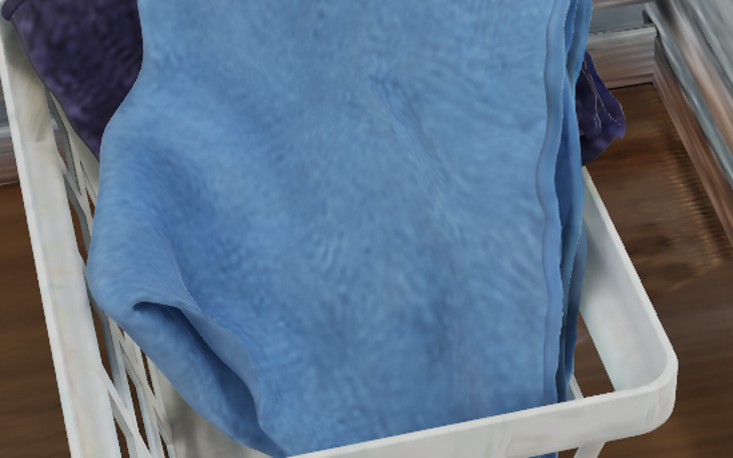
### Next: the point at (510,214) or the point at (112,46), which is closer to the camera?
point at (510,214)

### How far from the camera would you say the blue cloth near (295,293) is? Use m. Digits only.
0.426

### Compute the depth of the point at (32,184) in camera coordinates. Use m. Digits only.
0.441

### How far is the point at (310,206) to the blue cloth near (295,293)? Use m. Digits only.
0.016

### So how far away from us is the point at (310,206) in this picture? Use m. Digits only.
0.426

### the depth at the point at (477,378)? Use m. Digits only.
0.412

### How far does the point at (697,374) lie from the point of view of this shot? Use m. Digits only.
0.471

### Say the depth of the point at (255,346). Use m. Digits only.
0.423

